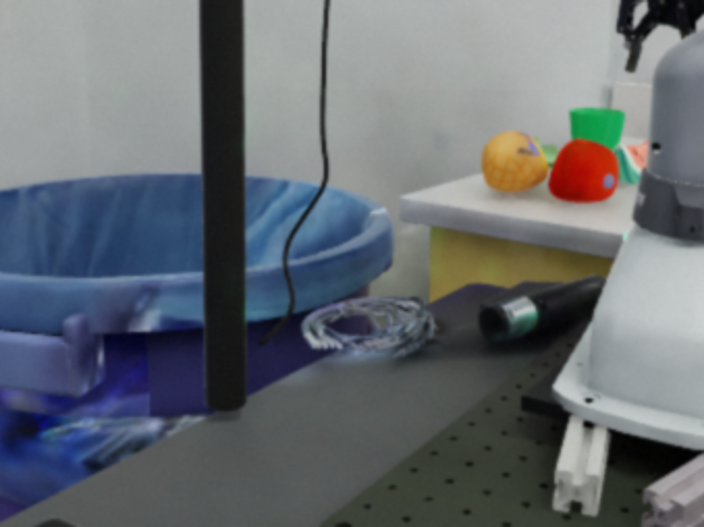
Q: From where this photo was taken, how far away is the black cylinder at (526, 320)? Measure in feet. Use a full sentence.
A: The estimated depth of the black cylinder at (526, 320) from the camera is 2.8 feet.
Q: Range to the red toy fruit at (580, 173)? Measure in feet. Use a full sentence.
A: The red toy fruit at (580, 173) sits 3.6 feet from the camera.
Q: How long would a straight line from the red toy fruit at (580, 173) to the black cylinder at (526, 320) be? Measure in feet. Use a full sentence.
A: In the real scene, the red toy fruit at (580, 173) and the black cylinder at (526, 320) are separated by 1.0 feet, point to point.
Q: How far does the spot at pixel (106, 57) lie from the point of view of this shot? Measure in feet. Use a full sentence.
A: The photo places the spot at pixel (106, 57) at a depth of 4.9 feet.
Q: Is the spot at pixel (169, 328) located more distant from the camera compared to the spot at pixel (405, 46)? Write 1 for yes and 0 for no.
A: 0
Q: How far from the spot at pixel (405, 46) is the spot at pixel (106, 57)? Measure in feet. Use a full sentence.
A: The distance separating the spot at pixel (106, 57) and the spot at pixel (405, 46) is roughly 1.5 feet.
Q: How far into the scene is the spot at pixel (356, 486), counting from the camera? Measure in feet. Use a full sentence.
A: The range from the camera to the spot at pixel (356, 486) is 2.1 feet.
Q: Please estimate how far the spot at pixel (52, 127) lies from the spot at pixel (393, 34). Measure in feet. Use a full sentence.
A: The spot at pixel (52, 127) and the spot at pixel (393, 34) are 1.8 feet apart.
